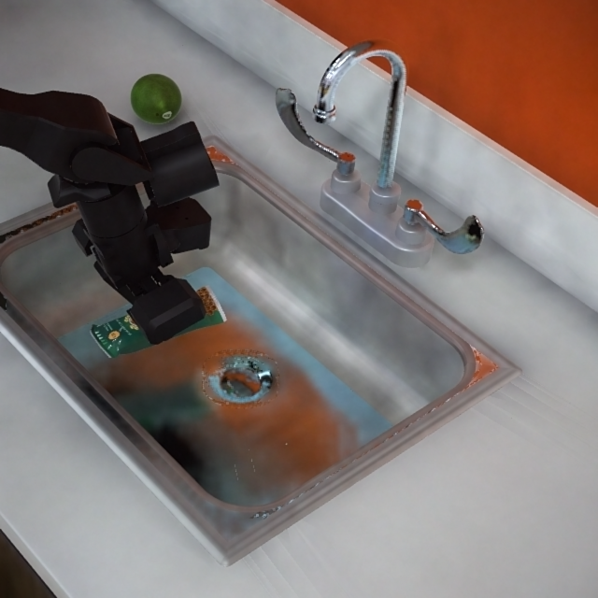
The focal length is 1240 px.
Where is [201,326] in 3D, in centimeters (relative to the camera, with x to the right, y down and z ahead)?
(-10.1, 2.8, 127.6)

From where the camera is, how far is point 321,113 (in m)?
1.169

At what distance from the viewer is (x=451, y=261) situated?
1.302 meters

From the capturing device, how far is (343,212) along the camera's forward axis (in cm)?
131.8

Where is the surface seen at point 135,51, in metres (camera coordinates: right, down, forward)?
(-0.207, -0.312, 1.562)

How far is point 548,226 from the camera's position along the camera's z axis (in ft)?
4.134

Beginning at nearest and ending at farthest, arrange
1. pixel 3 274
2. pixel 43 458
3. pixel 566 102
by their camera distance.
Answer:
pixel 43 458 < pixel 566 102 < pixel 3 274

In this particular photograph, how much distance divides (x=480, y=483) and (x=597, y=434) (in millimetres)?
131

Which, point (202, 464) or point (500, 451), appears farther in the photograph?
point (202, 464)

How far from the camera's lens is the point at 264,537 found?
1.019m

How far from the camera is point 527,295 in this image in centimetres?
126.9

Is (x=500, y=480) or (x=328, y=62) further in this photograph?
(x=328, y=62)

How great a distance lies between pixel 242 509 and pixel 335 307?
36.0 cm

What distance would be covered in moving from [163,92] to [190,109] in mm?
71

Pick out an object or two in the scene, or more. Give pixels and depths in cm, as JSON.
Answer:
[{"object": "faucet handle", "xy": [290, 99], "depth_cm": 132.4}, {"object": "faucet spout", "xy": [362, 50], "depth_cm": 114.7}, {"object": "green lime", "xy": [153, 95], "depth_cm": 140.7}]

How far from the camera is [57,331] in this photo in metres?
1.340

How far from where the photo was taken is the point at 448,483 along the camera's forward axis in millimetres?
1078

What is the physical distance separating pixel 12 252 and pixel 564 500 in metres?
0.605
